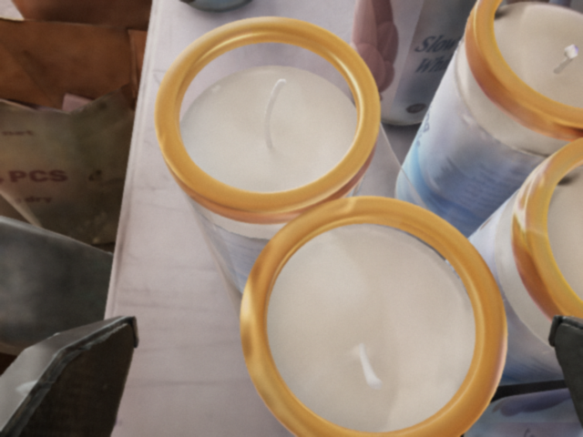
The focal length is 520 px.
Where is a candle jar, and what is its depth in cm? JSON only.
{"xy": [407, 340], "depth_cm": 15.4}
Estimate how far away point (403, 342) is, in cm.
15.4
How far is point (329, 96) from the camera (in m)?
0.186
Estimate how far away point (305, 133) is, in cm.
18.3
